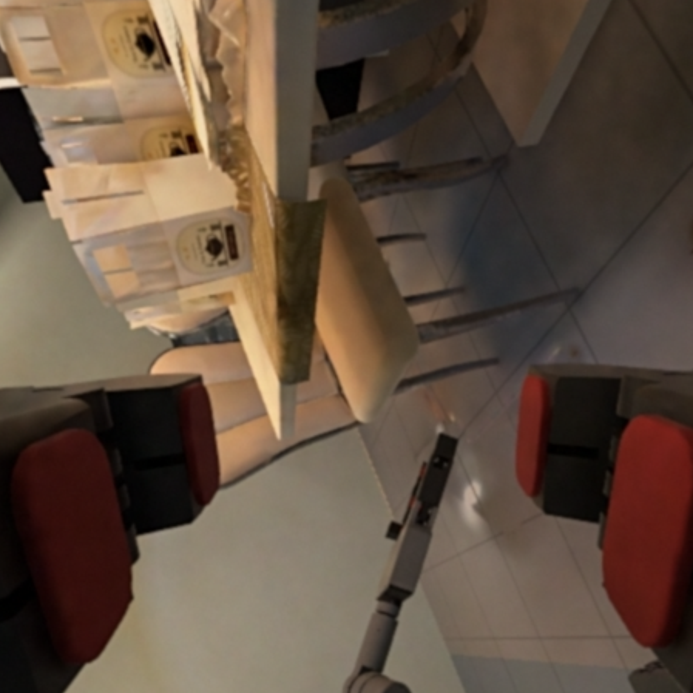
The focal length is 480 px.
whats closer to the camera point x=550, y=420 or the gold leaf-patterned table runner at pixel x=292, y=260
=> That's point x=550, y=420.
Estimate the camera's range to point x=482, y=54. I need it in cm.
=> Its depth is about 133.6 cm.
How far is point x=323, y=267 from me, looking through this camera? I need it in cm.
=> Maybe 131.8 cm.
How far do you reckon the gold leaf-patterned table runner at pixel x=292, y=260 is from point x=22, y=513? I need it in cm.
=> Around 56.5 cm, point to point.
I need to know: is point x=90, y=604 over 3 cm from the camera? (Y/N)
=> Y
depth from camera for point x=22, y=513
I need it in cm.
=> Depth: 5.8 cm.
